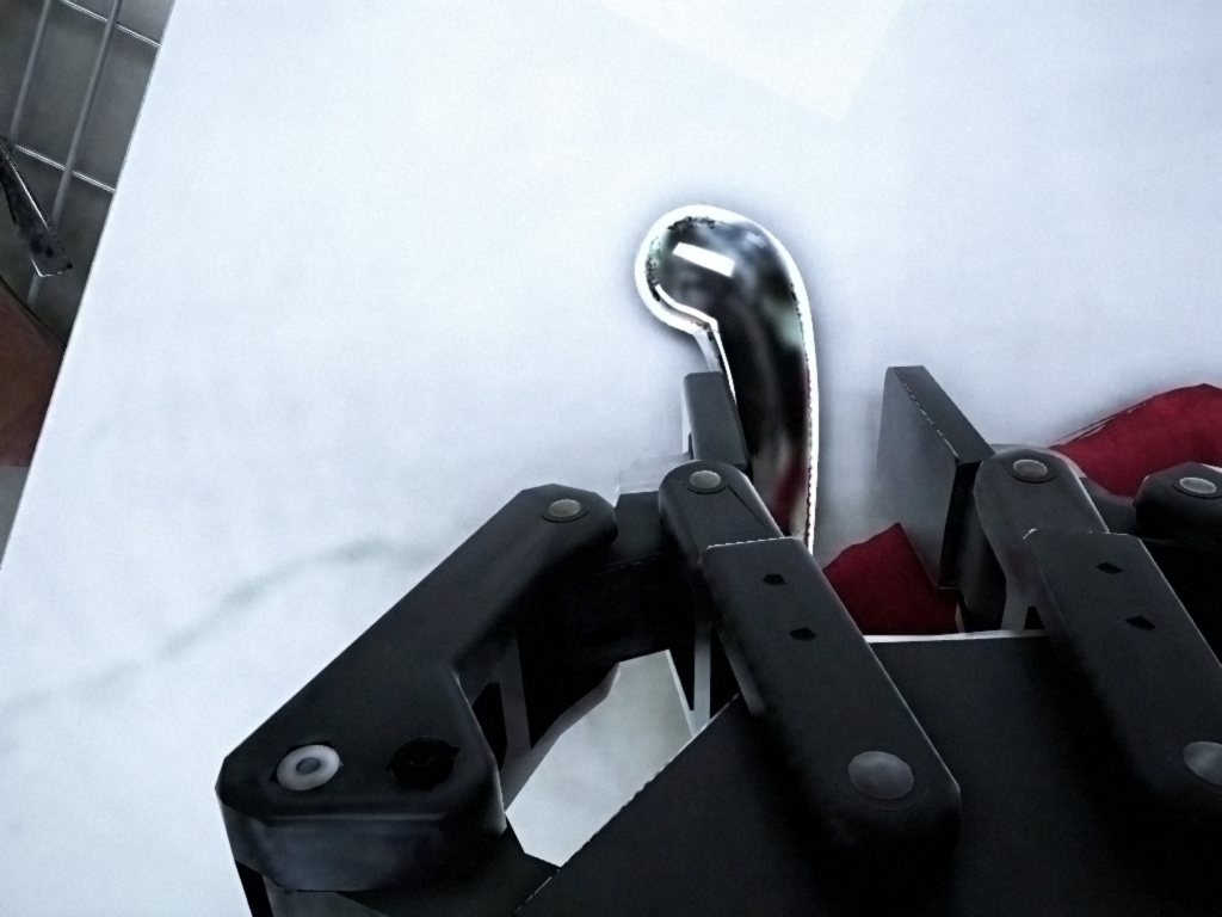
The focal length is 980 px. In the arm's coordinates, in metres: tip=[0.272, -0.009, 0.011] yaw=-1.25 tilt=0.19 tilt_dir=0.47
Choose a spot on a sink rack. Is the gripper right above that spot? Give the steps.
Sink rack: at (102, 53)
Spot straight below the gripper: (795, 413)
Gap right in the image ≈ -0.231 m
Gap up in the image ≈ 0.094 m
Image right, in the arm's axes = (cos(yaw), sin(yaw)) = (cos(-1.25), sin(-1.25)) = (0.315, -0.949)
Image up, in the arm's axes = (-sin(yaw), cos(yaw)) = (0.949, 0.315)
Move = gap right * image right + gap up * image up = -0.231 * (0.315, -0.949) + 0.094 * (0.949, 0.315) = (0.016, 0.249) m
Target = tip + move = (0.272, -0.009) + (0.016, 0.249) = (0.288, 0.240) m
Length of the move = sqrt(0.016^2 + 0.249^2) = 0.250 m
Lined up (within 0.02 m)? 0.250 >= 0.02, so no
